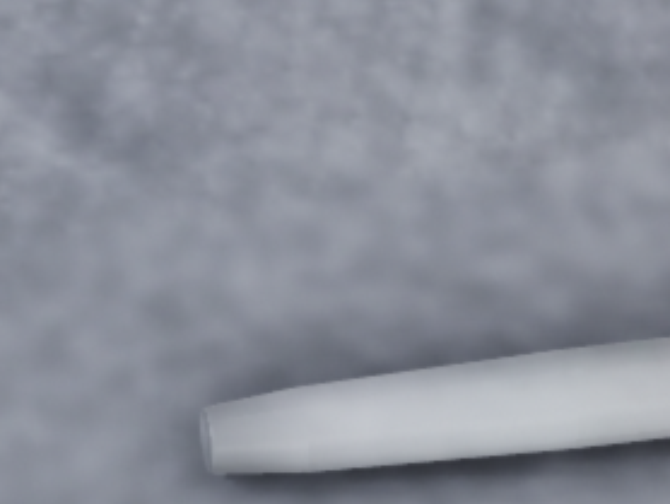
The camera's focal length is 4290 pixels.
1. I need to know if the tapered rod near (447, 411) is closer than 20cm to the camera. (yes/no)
no
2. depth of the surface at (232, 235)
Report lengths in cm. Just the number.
54.0
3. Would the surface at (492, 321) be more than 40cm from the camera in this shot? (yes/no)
yes
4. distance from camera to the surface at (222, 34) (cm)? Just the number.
55.4
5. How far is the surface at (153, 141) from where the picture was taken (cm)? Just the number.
54.5
